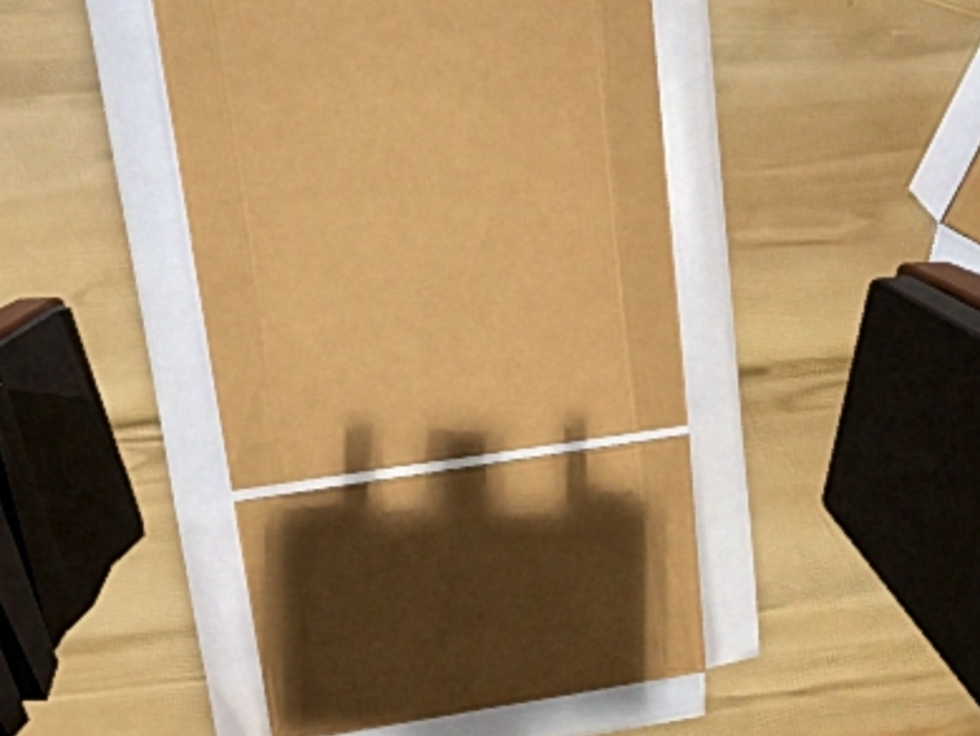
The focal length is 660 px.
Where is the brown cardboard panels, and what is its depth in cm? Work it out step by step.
Pixel: (527, 102)
Opposite edges: (136, 275), (720, 178)
Size in the image = sqrt((720 - 136)**2 + (275 - 178)**2) = 592 px
Real size ~ 23.9 cm
Depth = focal length * real size / size in the image = 660 * 23.9 / 592 = 26.6 cm
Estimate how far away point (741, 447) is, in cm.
28.5
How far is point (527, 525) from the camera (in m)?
0.279
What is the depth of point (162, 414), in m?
0.260
